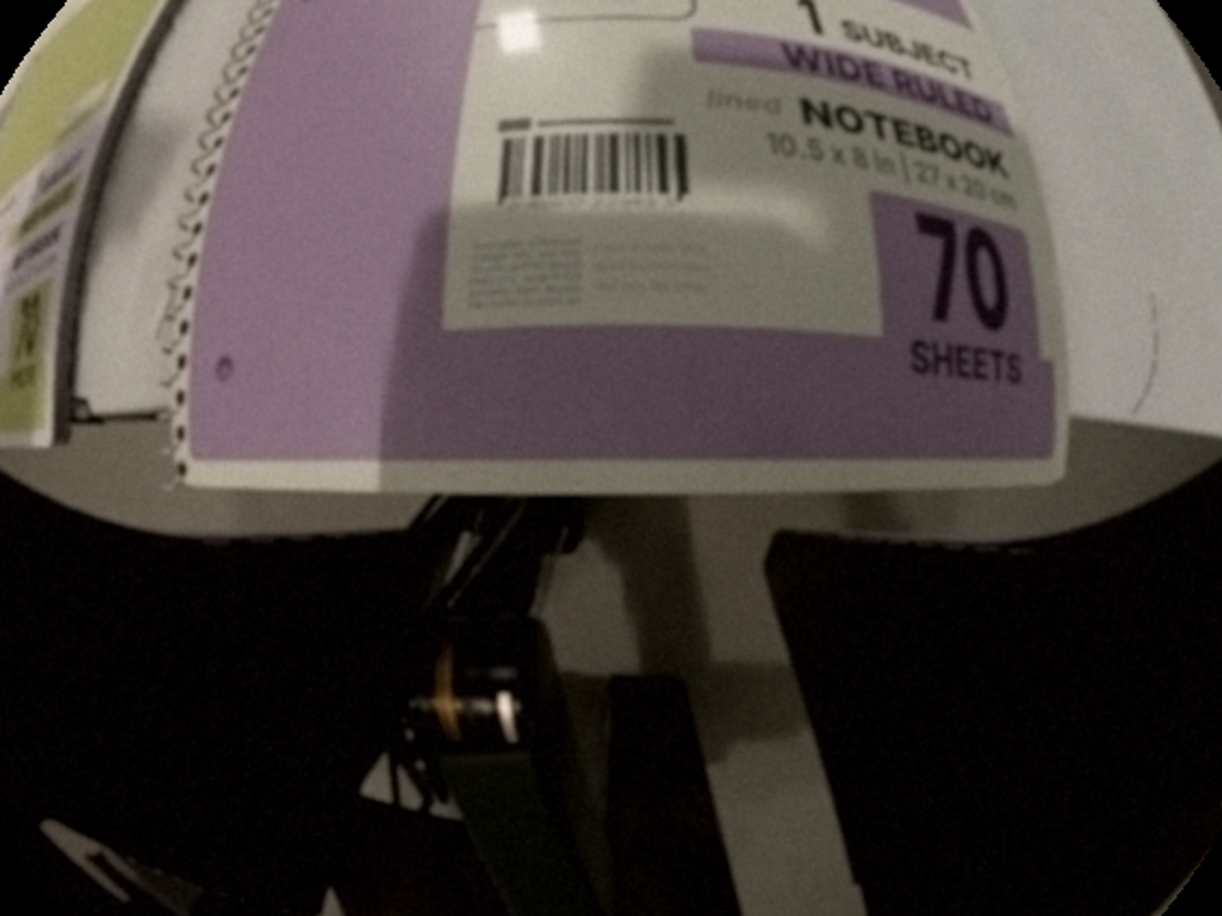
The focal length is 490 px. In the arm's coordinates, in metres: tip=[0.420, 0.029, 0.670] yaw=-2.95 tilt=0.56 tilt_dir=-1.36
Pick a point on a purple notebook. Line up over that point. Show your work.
Purple notebook: at (561, 16)
Spot straight below the gripper: (614, 440)
Gap right in the picture ≈ -0.008 m
Gap up in the picture ≈ 0.113 m
Picture right, in the arm's axes = (cos(yaw), sin(yaw)) = (cos(-2.95), sin(-2.95)) = (-0.982, -0.190)
Picture up, in the arm's axes = (-sin(yaw), cos(yaw)) = (0.190, -0.982)
Move = gap right · picture right + gap up · picture up = -0.008 · (-0.982, -0.190) + 0.113 · (0.190, -0.982) = (0.029, -0.109) m
New position = tip + move = (0.420, 0.029) + (0.029, -0.109) = (0.449, -0.080) m
Length of the move = √(0.029² + (-0.109)²) = 0.113 m
Lined up to begin with (within 0.02 m)? 0.113 ≥ 0.02, so no
